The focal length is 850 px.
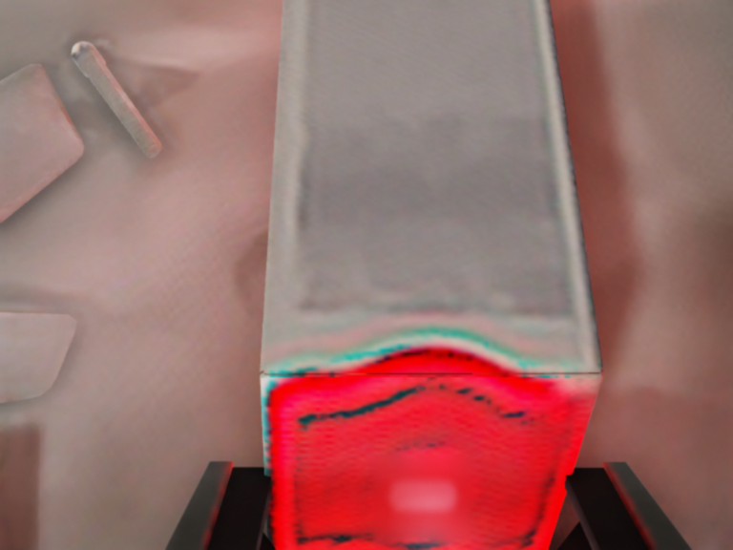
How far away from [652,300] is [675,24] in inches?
3.81

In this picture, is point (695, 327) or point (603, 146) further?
point (603, 146)

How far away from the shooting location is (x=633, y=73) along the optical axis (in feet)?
0.810

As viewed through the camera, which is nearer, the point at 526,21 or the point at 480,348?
the point at 480,348

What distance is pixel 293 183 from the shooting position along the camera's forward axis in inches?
6.32

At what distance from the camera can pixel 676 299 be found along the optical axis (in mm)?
211

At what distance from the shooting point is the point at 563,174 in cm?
16.3

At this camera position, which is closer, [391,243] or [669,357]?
[391,243]

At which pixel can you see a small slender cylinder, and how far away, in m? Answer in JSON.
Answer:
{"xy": [119, 105], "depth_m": 0.230}

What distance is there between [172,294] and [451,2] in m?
0.096

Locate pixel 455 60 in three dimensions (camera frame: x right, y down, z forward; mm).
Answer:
(19, -45, 177)

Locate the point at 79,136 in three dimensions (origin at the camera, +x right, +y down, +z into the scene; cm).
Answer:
(-7.8, -3.8, 23.0)

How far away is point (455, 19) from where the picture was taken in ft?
0.602

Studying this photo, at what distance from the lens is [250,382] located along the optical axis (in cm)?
19.9

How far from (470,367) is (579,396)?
2.0cm

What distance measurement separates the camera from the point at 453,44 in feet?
0.590

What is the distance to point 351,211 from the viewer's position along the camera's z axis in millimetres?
157

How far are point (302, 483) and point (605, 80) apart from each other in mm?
155
